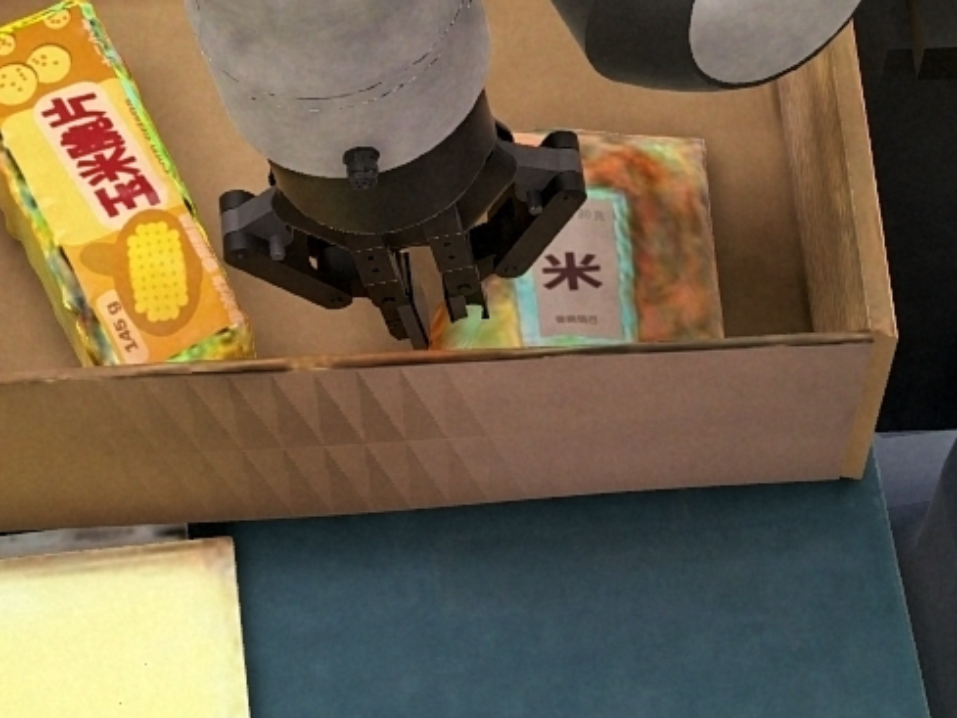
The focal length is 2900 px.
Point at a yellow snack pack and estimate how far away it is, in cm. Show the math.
Position in the image: (114, 220)
Edges: (21, 244), (176, 168)
Apparent size = sqrt((176 - 21)**2 + (244 - 168)**2) = 173 px
Actual size ~ 6.8 cm
Depth = focal length * actual size / apparent size = 2900 * 6.8 / 173 = 114.0 cm
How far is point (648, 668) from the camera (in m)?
1.041
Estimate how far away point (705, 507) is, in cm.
107.0
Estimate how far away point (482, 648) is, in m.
1.045
